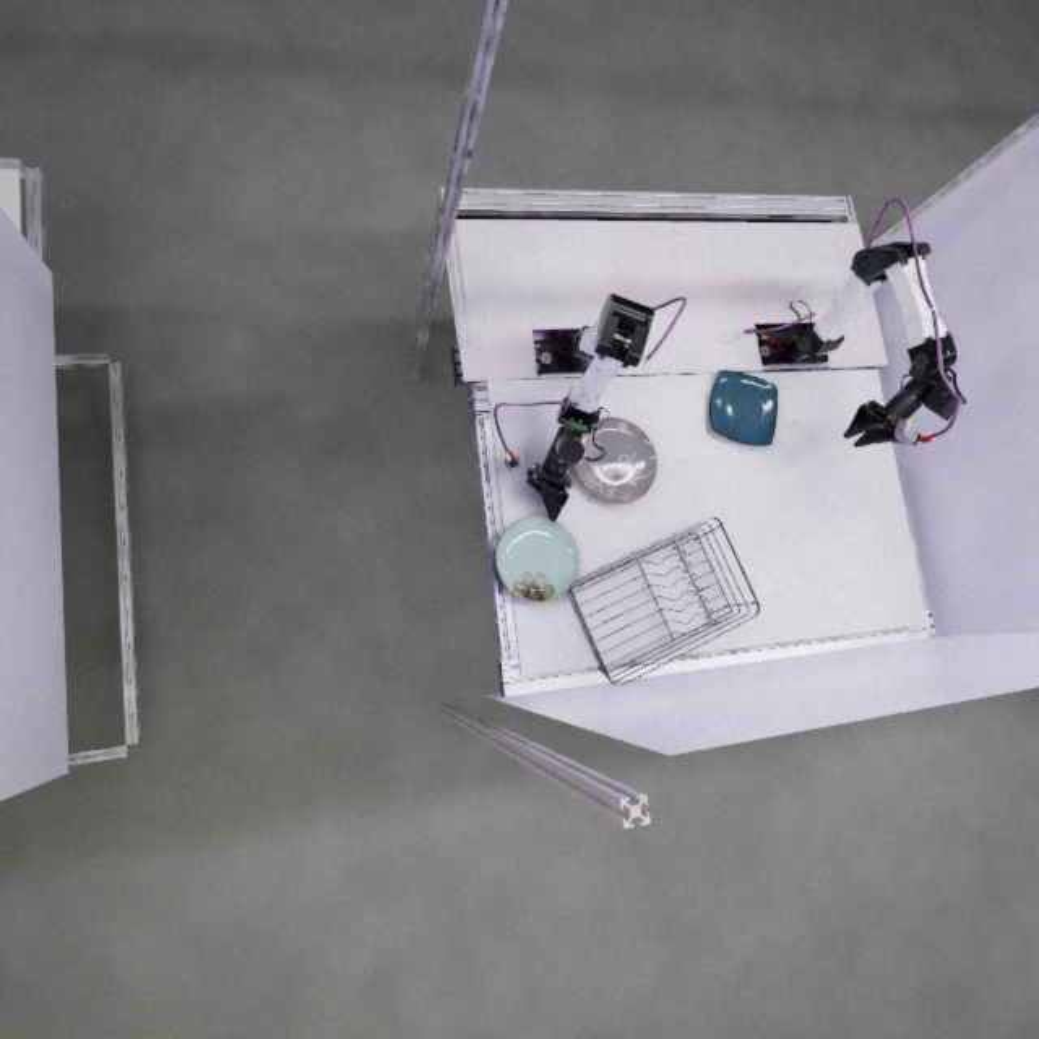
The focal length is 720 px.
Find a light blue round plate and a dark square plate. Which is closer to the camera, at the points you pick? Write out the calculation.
Light blue round plate: at (534, 547), depth ≈ 168.2 cm
Dark square plate: at (731, 400), depth ≈ 187.1 cm
Depths: 168.2 < 187.1
Closer: light blue round plate
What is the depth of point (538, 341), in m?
1.841
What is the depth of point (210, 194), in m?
2.450
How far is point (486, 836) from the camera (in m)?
2.276
